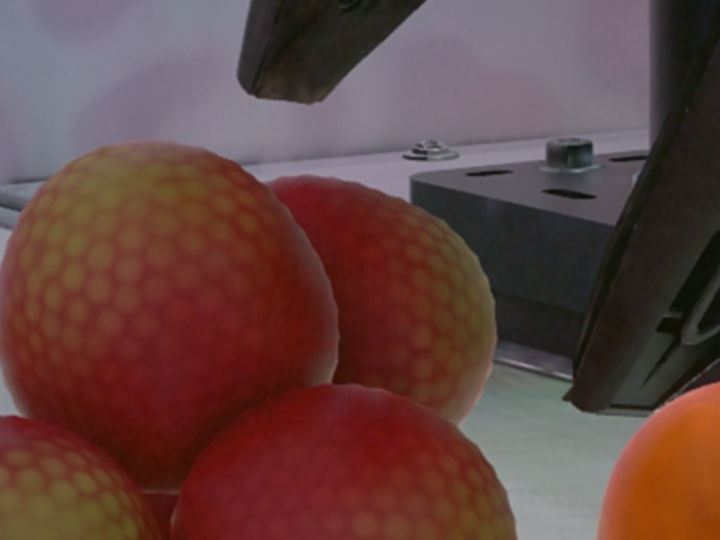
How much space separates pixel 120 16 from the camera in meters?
1.242

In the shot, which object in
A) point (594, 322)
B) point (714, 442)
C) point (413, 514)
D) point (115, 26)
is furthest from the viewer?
point (115, 26)

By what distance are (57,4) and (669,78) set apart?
0.331 meters

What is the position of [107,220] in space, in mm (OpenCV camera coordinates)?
(-28, -5, 537)

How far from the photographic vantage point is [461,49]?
1293 millimetres

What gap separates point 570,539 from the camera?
2.627ft

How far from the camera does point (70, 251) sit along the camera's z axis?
53.7 cm

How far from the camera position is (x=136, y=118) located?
1.248m

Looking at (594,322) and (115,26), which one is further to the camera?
(115,26)

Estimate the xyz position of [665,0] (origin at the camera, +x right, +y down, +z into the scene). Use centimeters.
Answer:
(5.8, -5.1, 93.1)

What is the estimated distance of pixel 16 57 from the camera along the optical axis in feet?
4.034

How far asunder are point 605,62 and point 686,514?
640 mm

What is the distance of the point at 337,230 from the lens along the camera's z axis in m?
0.574

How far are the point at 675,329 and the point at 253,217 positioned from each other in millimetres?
53

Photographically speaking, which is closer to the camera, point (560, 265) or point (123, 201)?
point (123, 201)

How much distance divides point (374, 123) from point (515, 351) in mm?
316

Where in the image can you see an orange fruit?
(693, 514)

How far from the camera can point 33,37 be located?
123.1cm
